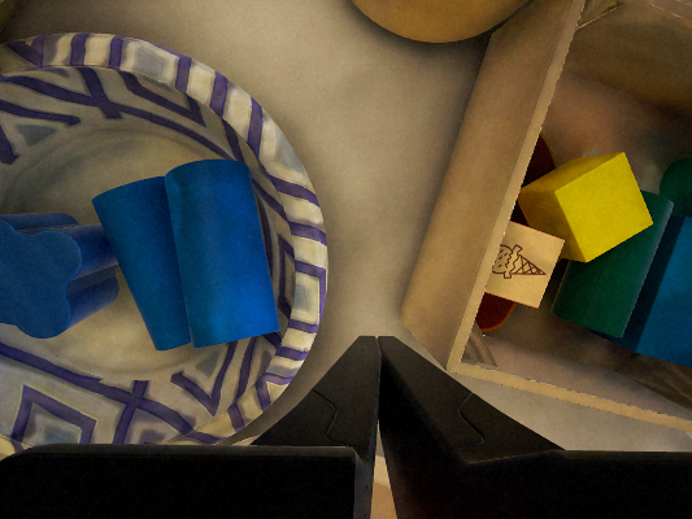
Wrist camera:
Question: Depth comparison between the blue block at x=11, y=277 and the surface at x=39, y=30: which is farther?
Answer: surface at x=39, y=30

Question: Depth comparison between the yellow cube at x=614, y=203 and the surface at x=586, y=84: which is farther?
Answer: surface at x=586, y=84

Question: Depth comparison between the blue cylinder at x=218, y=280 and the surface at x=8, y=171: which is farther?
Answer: surface at x=8, y=171

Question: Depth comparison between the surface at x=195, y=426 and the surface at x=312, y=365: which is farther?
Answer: surface at x=312, y=365

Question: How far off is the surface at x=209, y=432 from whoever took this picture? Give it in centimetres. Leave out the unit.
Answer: 15.9

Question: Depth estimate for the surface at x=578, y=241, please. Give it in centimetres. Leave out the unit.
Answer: 15.7

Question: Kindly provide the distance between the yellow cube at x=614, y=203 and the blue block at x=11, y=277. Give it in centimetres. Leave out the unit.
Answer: 20.2

